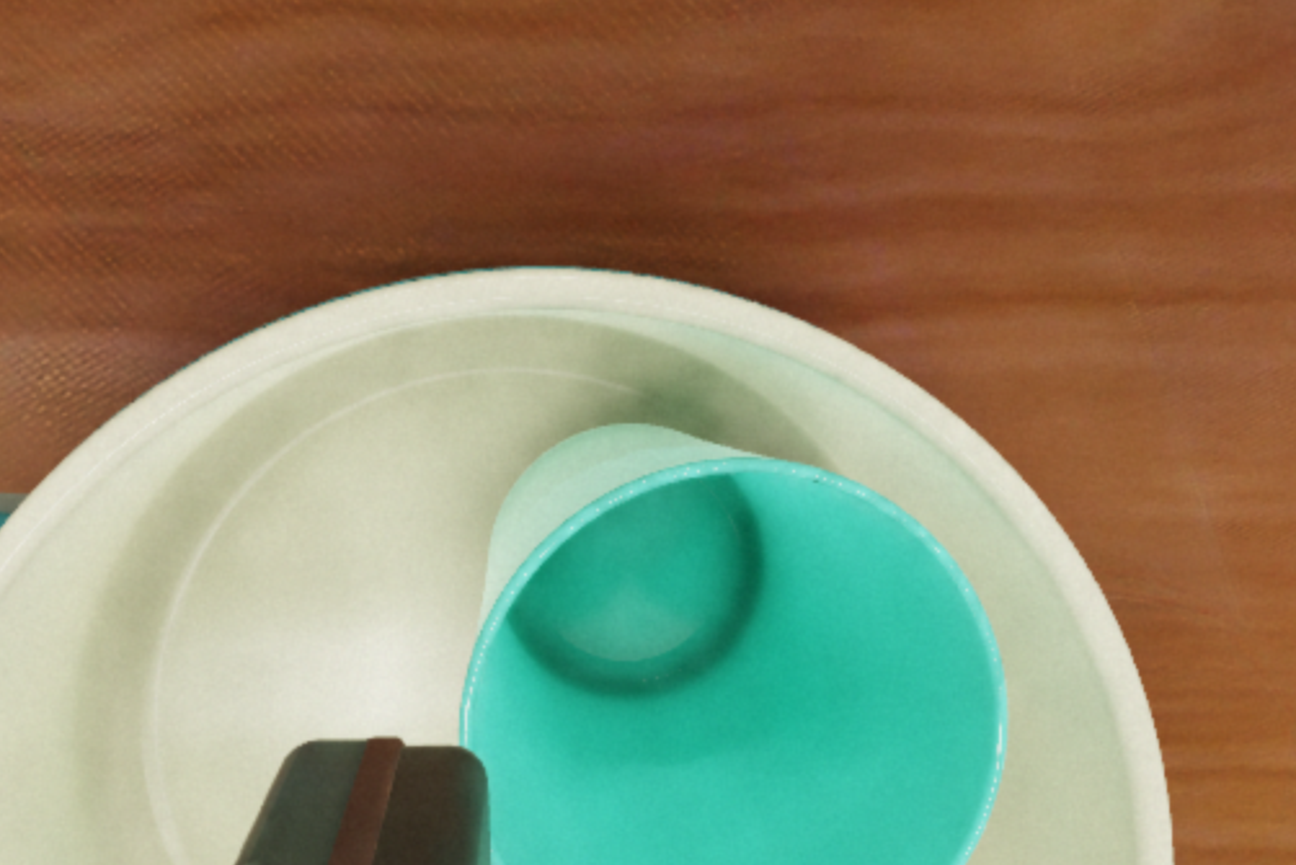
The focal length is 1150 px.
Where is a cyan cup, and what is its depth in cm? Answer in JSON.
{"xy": [659, 675], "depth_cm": 16.2}
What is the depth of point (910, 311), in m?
0.167
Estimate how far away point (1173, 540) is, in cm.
17.3
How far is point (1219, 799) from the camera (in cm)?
17.7
